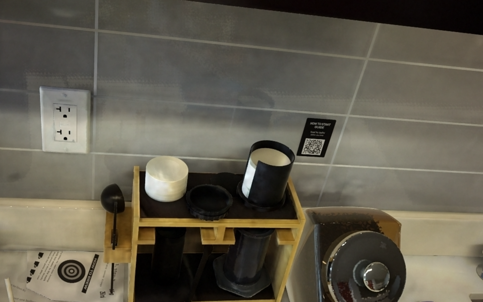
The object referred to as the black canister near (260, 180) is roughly 11.0 centimetres long.
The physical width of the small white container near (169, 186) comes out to 6.1 centimetres.
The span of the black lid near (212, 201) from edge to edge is 6.8 centimetres.
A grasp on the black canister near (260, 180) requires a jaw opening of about 6.8 centimetres.
